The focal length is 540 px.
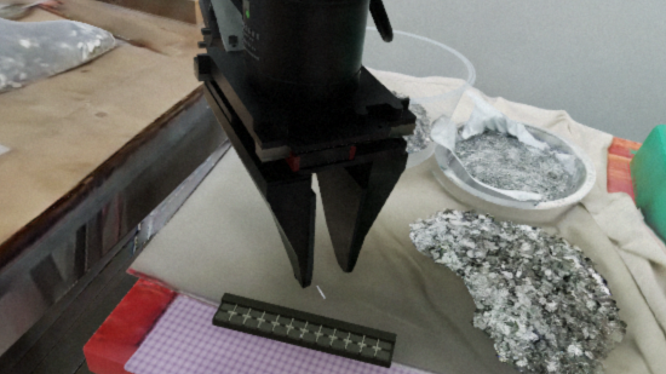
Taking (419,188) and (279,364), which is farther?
(419,188)

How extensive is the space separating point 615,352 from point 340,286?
16.0 centimetres

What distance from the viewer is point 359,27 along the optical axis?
0.246 meters

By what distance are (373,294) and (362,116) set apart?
111mm

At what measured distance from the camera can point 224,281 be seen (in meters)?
0.309

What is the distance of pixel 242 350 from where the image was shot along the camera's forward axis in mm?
271

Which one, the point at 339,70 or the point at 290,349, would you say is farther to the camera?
the point at 290,349

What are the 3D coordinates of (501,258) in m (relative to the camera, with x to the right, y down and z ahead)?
(0.108, 0.046, 0.337)

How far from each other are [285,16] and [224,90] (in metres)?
0.059

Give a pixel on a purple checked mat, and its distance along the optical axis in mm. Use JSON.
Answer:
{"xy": [190, 357], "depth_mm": 265}

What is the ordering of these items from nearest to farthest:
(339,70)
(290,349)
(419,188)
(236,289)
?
(339,70) → (290,349) → (236,289) → (419,188)

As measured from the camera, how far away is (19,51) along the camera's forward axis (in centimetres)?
43.6

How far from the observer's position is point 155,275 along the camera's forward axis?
30.8 cm

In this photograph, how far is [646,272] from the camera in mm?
325

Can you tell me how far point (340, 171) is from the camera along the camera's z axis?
29.0 cm

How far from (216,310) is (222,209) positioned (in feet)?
0.281

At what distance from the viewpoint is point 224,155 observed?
0.410m

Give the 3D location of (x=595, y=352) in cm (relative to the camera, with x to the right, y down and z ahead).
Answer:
(14.5, 9.1, 28.5)
